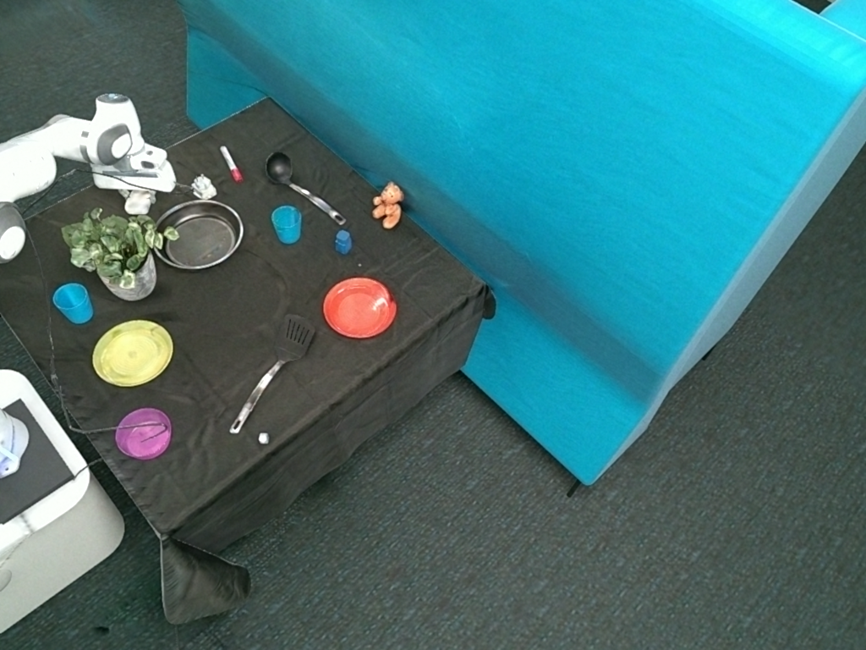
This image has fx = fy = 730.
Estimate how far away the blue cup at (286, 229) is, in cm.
196.7
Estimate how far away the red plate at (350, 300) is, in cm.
188.2
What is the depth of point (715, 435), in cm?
238.6
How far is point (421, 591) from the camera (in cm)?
206.0
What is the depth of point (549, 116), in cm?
135.5
